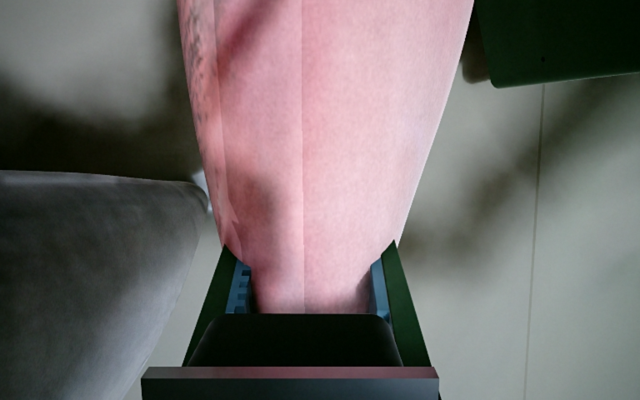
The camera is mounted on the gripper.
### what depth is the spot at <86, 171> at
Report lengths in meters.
0.426 meters

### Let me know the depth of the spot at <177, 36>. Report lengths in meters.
0.430 meters

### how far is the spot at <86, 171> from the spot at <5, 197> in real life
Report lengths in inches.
9.7 inches

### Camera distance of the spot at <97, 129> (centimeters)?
42.4 centimeters

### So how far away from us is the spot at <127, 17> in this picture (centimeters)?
41.6 centimeters

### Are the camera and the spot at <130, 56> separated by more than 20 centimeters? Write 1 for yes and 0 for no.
1

